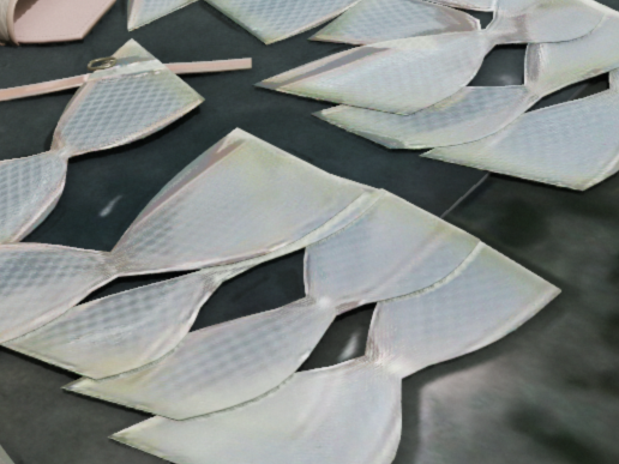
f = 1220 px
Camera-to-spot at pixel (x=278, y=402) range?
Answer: Maybe 55.1 centimeters.
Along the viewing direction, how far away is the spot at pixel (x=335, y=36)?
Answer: Looks like 81.3 centimeters.
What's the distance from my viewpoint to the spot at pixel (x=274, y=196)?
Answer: Roughly 67.3 centimeters from the viewpoint.
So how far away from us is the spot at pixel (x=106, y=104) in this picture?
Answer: 77.2 centimeters, roughly.
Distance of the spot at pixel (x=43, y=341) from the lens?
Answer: I'd estimate 60.2 centimeters.
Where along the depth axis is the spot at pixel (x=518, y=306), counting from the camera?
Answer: I'd estimate 58.3 centimeters.
